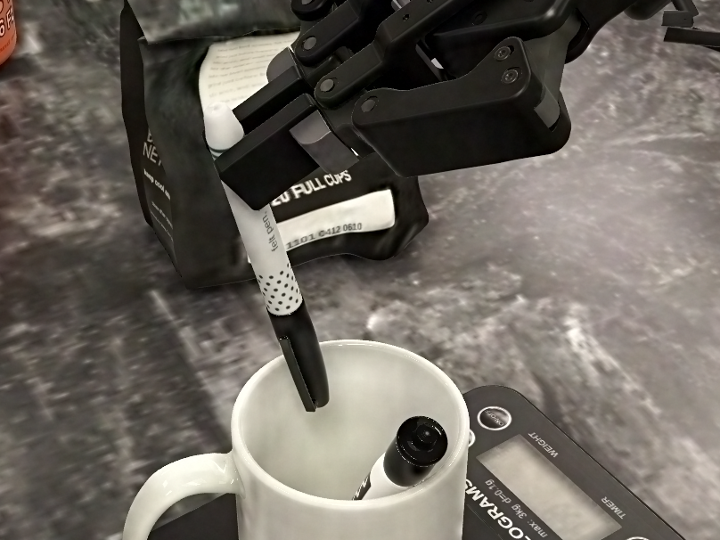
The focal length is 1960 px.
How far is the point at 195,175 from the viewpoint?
879 millimetres

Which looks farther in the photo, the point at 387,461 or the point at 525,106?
the point at 387,461

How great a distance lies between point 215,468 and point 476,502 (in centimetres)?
15.8

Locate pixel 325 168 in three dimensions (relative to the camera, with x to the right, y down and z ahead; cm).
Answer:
(-1.0, -3.1, 59.2)

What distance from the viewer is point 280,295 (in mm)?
640

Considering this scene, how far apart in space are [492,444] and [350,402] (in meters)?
0.117

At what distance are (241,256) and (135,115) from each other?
0.082 metres

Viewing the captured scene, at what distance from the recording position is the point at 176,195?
2.887 ft

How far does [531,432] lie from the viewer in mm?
819

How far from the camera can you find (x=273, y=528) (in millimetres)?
660

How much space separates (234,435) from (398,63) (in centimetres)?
15.4

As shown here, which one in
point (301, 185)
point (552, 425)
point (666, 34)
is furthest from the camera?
point (301, 185)

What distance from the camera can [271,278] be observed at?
0.635 m

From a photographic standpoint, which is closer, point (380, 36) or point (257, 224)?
point (380, 36)

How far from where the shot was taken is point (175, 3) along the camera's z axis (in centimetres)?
84.0

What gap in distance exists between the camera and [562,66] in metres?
0.561

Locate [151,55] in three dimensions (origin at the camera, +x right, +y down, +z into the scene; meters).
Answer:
(-0.091, -0.094, 0.854)
